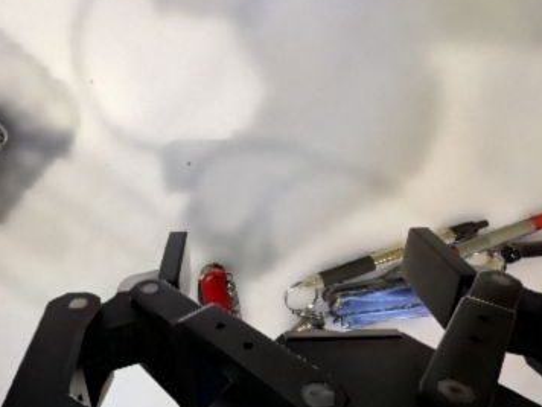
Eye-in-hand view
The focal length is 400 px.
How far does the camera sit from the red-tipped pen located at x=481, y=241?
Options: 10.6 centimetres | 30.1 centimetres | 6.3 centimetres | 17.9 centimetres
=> 30.1 centimetres
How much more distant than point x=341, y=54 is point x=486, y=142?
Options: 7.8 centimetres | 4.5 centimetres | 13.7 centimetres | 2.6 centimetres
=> 4.5 centimetres
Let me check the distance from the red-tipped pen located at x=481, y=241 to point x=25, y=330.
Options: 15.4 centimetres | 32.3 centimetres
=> 32.3 centimetres
